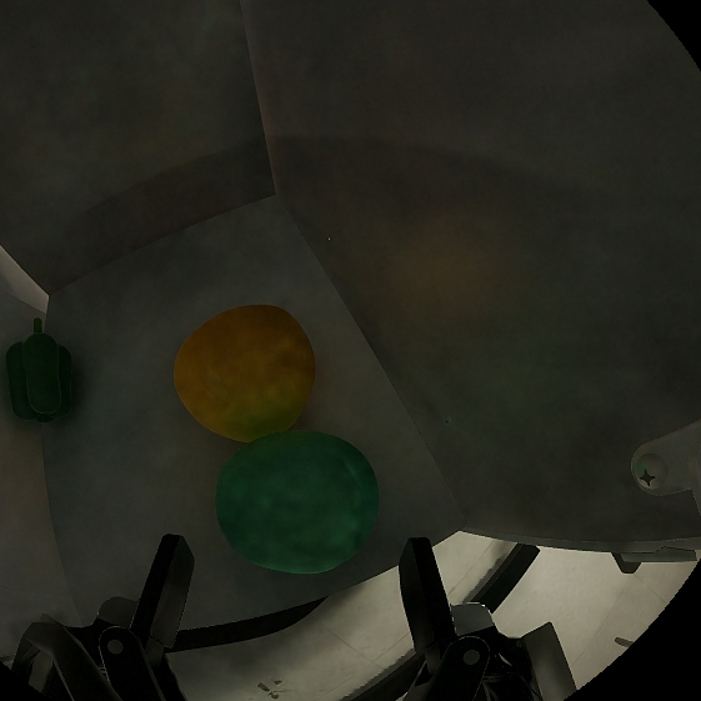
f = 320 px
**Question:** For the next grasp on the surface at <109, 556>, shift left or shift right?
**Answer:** Left

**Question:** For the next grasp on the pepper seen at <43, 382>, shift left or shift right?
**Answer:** Left

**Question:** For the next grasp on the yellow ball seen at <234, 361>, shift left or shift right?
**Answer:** Left

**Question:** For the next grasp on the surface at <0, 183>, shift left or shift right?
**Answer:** Left

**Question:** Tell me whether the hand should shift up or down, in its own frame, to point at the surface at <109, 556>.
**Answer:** Down

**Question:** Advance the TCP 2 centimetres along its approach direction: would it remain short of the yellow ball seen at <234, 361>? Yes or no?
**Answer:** Yes

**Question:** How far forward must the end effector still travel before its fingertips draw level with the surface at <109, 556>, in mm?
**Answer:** 6 millimetres

